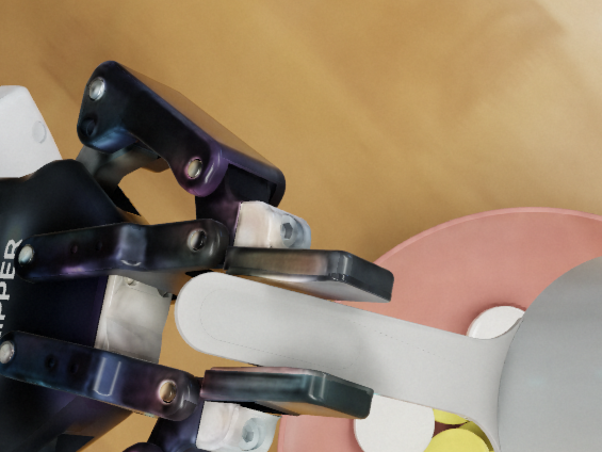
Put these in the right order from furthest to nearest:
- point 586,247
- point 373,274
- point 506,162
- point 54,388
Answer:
point 506,162 > point 586,247 > point 54,388 > point 373,274

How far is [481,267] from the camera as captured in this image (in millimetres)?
717

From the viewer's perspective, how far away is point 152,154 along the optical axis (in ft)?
1.747

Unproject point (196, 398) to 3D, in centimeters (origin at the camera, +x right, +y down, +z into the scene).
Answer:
(-2.5, 4.1, 48.1)

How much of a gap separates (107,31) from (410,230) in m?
0.137

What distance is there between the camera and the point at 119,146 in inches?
20.78

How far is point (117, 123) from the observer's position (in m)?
0.520

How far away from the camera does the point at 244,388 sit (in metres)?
0.470

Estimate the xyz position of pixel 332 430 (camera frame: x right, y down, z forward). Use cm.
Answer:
(1.1, 7.1, 71.4)

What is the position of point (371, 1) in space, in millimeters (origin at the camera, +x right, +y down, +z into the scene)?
(26, -84, 767)

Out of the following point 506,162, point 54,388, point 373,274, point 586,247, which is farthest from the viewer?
point 506,162

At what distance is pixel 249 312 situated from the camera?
0.474 meters

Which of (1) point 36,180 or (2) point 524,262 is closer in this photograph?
(1) point 36,180

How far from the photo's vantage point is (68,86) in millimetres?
763

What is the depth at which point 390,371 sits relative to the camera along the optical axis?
487mm

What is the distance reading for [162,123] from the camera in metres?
0.509

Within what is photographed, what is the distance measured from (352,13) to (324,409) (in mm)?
325

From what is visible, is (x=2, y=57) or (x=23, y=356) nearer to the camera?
(x=23, y=356)

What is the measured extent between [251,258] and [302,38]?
296mm

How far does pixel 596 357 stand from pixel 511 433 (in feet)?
0.120

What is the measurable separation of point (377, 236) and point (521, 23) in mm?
97

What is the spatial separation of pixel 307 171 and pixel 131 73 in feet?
0.767
